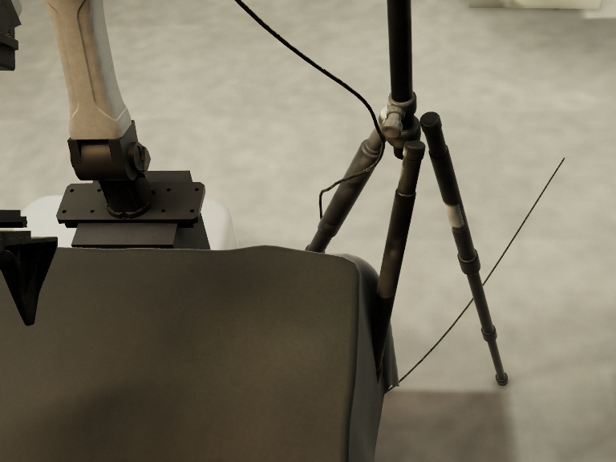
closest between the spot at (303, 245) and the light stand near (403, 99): the light stand near (403, 99)
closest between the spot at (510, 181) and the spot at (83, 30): the spot at (83, 30)
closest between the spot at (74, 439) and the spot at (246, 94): the spot at (74, 439)
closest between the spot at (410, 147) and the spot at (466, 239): the spot at (410, 147)
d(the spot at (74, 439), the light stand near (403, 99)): 521 millimetres
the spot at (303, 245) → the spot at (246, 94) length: 660 millimetres
